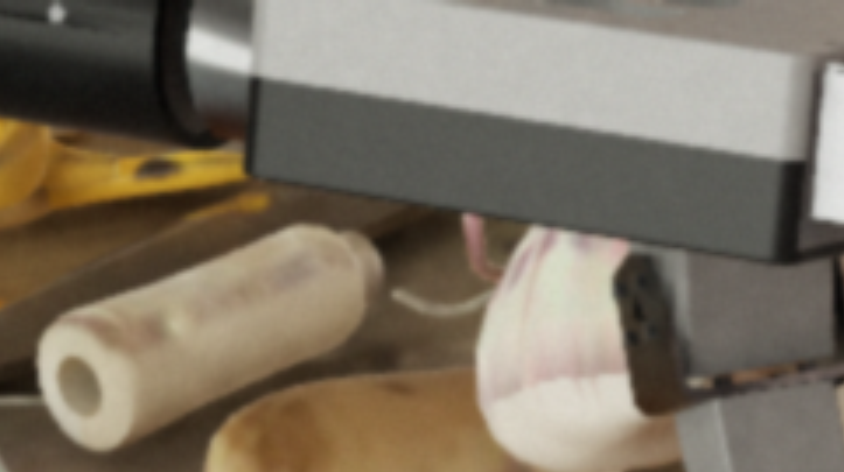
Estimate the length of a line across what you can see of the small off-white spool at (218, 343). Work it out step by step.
Real span ≈ 2.7 cm
Opposite edges: (185, 273), (239, 387)
Span in pixels = √((239 − 185)² + (387 − 273)²) = 126 px
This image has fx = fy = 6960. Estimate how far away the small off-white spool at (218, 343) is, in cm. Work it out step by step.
Distance = focal length × real span ÷ span in pixels = 6960 × 2.7 ÷ 126 = 149.1 cm
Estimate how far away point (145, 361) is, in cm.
148.7
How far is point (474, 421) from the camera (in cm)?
146.7
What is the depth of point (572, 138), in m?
1.23
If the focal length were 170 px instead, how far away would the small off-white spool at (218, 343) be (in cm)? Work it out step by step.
Distance = focal length × real span ÷ span in pixels = 170 × 2.7 ÷ 126 = 3.6 cm
